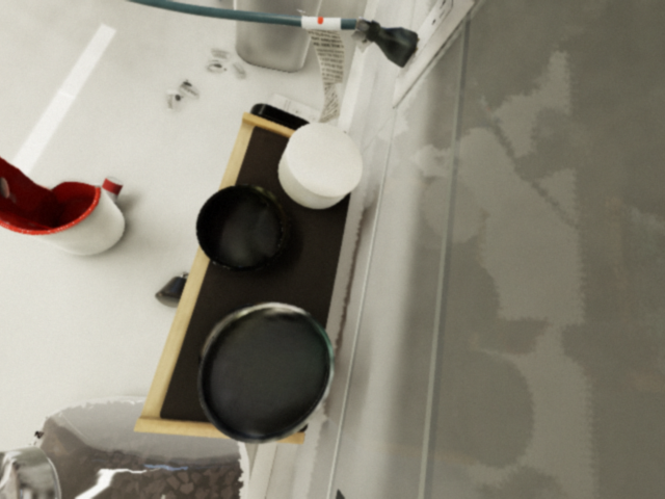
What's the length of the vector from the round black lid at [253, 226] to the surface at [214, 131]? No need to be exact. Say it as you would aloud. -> Twenty-nine centimetres.
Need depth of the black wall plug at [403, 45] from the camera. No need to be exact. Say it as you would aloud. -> Twenty-eight centimetres.
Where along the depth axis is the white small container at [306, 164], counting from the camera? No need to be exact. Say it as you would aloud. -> Twenty-four centimetres.
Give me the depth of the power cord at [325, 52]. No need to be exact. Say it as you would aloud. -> Thirty-three centimetres.
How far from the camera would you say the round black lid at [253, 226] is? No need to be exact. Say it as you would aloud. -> Twenty-five centimetres.
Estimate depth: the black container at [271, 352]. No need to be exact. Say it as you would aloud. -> Sixteen centimetres.
